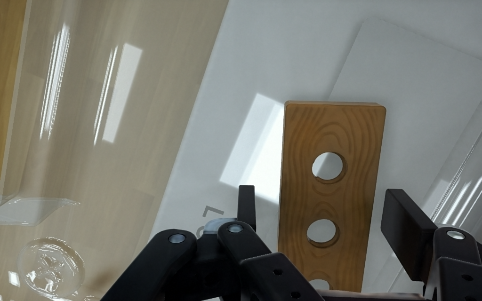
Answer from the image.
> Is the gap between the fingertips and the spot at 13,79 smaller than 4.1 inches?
no
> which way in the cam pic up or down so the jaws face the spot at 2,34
up
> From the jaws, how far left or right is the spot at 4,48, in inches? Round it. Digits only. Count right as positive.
-9
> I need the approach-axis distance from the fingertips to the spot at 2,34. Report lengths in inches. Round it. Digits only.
5
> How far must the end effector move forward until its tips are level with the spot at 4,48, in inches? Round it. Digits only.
5
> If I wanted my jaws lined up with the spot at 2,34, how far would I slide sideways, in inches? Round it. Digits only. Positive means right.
-8
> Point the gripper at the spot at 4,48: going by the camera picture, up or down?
up
